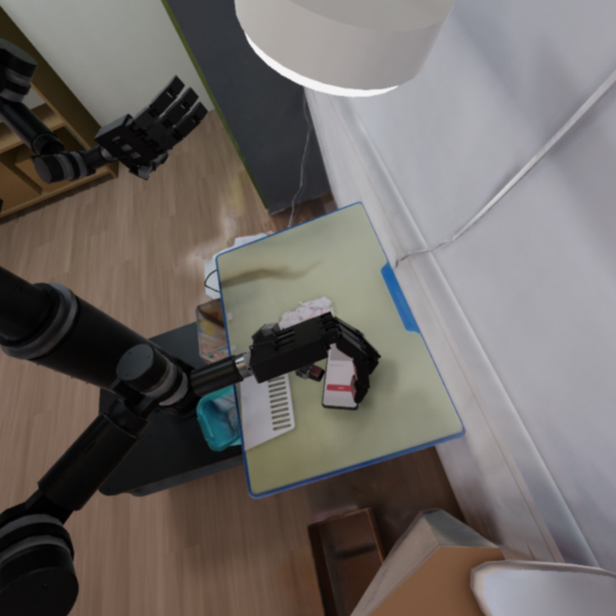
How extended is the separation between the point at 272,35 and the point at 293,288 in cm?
77.9

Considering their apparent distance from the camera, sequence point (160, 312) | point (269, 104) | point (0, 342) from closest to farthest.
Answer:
point (0, 342) < point (269, 104) < point (160, 312)

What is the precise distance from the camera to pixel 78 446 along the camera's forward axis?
22.43 inches

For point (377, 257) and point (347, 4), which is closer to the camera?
point (347, 4)

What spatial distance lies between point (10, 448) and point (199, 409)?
157.6 cm

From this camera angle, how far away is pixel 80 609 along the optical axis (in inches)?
56.40

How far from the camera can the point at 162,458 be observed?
121.3cm

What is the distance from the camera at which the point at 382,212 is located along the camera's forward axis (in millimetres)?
779

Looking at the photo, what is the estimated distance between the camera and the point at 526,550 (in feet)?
1.857

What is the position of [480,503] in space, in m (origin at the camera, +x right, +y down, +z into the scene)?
(0.385, 0.437, 0.827)

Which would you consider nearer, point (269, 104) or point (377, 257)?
point (377, 257)

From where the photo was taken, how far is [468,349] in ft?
1.787

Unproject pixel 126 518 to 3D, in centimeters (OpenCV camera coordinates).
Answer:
(-75.7, 87.7, 155.0)

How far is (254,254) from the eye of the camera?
3.447 feet

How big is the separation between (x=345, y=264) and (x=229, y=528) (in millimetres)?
1142

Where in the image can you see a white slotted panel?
(255, 391)

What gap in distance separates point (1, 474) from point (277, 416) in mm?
1819

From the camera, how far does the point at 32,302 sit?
0.734 meters
